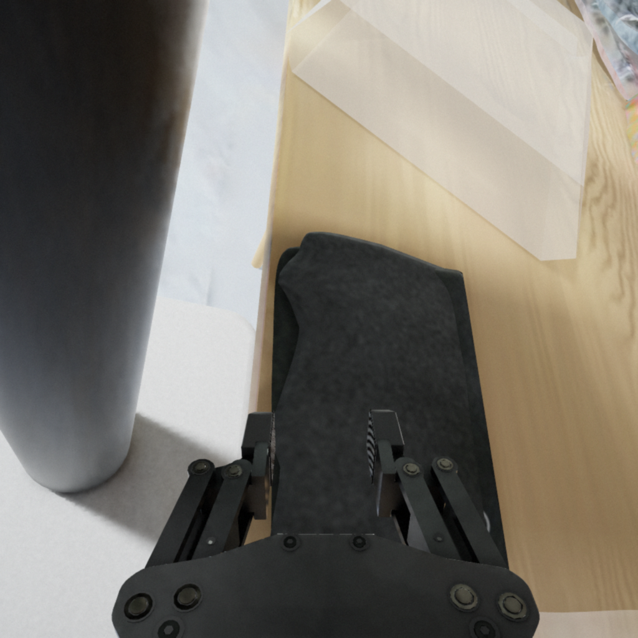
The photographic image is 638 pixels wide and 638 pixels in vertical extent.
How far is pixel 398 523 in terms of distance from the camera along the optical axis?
0.490ft

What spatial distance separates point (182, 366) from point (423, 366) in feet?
1.73

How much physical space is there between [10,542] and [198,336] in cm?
34.5

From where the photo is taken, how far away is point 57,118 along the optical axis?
146 millimetres

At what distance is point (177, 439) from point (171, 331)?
16.3cm

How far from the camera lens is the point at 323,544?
12.2 cm

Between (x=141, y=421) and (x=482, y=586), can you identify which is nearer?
(x=482, y=586)

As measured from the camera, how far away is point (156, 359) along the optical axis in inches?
29.30

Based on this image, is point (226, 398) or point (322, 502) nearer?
point (322, 502)

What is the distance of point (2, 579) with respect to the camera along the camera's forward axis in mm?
571

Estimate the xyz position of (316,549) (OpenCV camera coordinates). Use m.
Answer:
(-0.001, 0.054, 0.121)

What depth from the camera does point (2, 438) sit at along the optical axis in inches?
24.88

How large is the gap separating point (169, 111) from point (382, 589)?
0.16 meters

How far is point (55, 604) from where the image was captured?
0.58 metres

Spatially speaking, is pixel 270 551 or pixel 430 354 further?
pixel 430 354

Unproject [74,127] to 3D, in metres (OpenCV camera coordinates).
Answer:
(-0.072, -0.056, 0.151)

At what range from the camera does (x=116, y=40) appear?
0.14 metres
